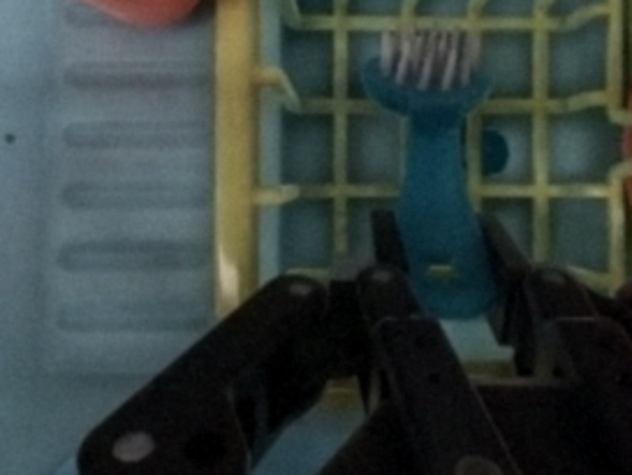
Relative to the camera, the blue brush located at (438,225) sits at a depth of 16.1 cm.
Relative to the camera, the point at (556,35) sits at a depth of 20.3 cm.
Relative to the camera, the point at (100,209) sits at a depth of 14.9 cm.
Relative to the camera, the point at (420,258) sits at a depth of 15.4 cm.
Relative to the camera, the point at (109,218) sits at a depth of 14.9 cm.
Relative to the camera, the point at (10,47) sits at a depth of 14.7 cm.
